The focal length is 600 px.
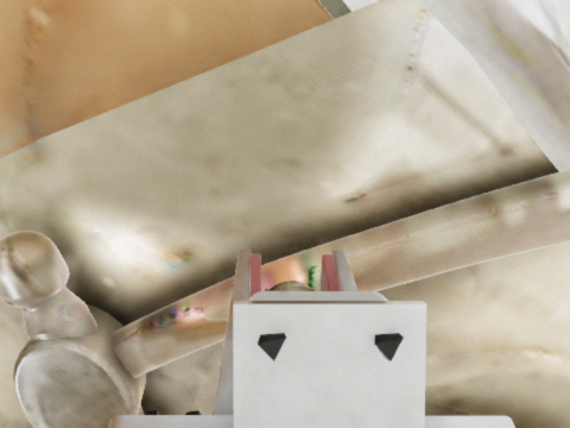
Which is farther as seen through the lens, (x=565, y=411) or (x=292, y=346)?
(x=565, y=411)

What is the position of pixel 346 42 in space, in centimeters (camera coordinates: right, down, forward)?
(2.3, -6.6, 22.9)

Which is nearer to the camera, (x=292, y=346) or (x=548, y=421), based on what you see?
(x=292, y=346)

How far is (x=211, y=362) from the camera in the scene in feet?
0.890

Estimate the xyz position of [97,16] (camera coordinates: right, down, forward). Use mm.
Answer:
(-71, -75, 223)

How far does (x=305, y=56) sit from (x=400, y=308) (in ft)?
0.538

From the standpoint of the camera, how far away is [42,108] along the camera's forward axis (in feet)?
0.765

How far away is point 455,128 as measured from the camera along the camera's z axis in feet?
0.794

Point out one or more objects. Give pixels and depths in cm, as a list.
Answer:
- hammer [89, 354]: 22.9 cm

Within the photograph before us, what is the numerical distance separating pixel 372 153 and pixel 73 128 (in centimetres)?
12.1

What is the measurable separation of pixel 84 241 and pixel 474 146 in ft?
0.546

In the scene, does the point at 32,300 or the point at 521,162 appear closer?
the point at 32,300

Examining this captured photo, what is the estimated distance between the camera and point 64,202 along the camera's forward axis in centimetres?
24.4

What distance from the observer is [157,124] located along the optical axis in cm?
23.6

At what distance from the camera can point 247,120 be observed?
0.237 meters

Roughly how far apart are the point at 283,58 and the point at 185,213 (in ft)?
0.244

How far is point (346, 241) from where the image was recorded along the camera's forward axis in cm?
23.9

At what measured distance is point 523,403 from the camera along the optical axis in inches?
11.23
